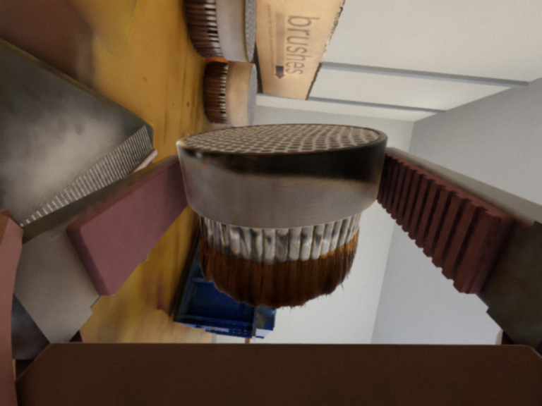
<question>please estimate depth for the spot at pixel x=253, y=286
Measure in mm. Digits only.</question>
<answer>86</answer>
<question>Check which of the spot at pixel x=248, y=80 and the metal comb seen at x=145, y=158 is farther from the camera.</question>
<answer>spot at pixel x=248, y=80</answer>
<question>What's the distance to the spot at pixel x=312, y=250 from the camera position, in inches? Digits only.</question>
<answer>3.3</answer>
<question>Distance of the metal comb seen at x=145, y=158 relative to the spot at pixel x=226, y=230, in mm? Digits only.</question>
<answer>113</answer>
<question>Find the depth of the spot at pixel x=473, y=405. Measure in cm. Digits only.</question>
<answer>1.6</answer>
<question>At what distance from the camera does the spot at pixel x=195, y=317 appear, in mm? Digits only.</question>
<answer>263</answer>
